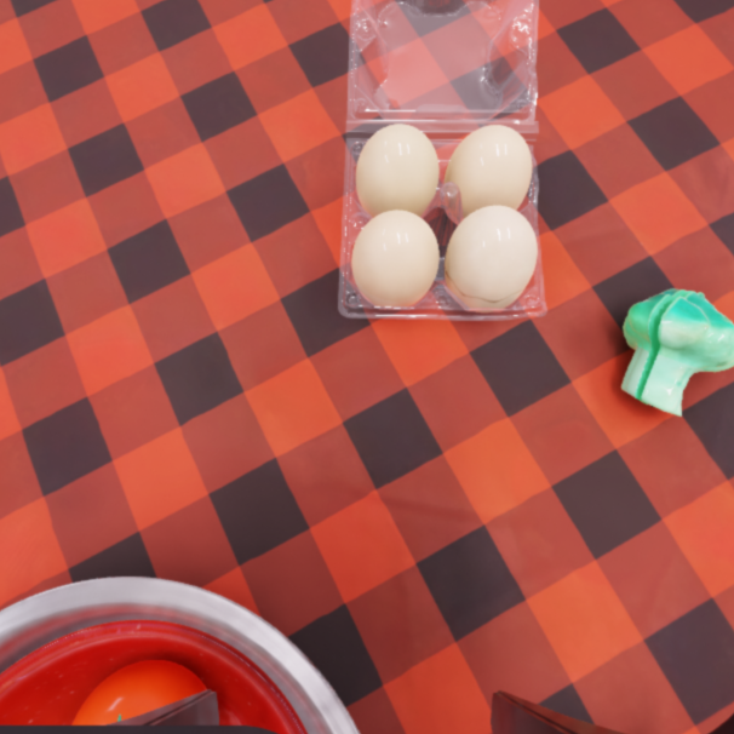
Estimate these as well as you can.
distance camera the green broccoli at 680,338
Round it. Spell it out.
Twenty-four centimetres.

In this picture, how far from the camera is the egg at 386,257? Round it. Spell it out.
Twenty-three centimetres.

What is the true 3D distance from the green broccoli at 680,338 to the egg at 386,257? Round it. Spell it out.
Fourteen centimetres.

